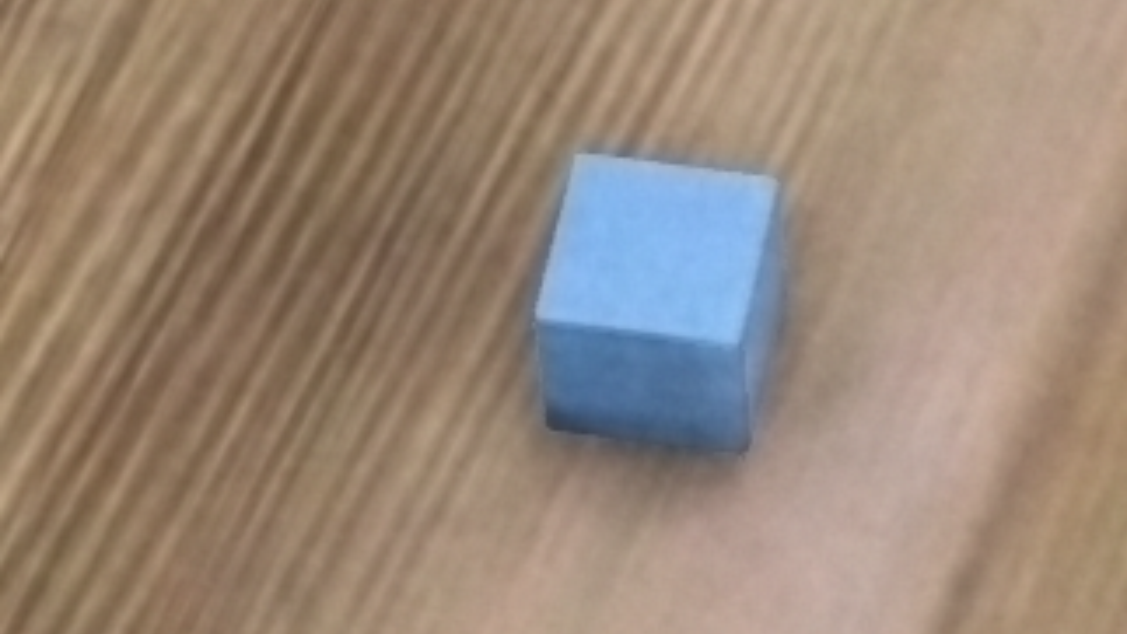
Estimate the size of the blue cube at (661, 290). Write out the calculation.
True size ≈ 3.8 cm
Opposite edges: (642, 440), (678, 165)
Apparent size = √((678 − 642)² + (440 − 165)²) = 277 px
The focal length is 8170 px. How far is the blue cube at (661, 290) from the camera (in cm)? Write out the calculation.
Depth = focal length × true size ÷ apparent size = 8170 × 3.8 ÷ 277 = 112.1 cm
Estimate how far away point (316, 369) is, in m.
1.127
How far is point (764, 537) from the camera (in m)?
1.107
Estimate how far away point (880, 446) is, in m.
1.116
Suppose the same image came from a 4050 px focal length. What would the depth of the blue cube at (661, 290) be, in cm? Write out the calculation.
Depth = focal length × true size ÷ apparent size = 4050 × 3.8 ÷ 277 = 55.6 cm
